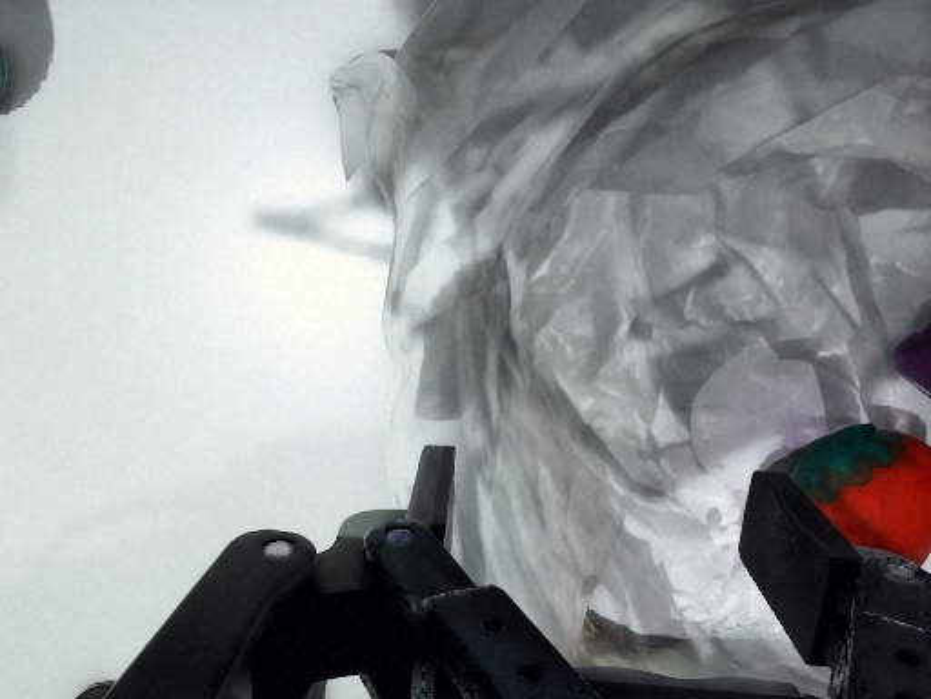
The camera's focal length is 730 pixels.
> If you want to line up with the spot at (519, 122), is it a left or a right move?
left
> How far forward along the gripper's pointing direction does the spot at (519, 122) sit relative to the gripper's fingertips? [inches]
2.0
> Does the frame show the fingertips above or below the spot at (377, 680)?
above
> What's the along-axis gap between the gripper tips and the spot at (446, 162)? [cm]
5.1
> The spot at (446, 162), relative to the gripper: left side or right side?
left
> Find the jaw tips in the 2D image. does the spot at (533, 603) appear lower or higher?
lower
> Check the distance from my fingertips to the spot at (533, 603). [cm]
8.1
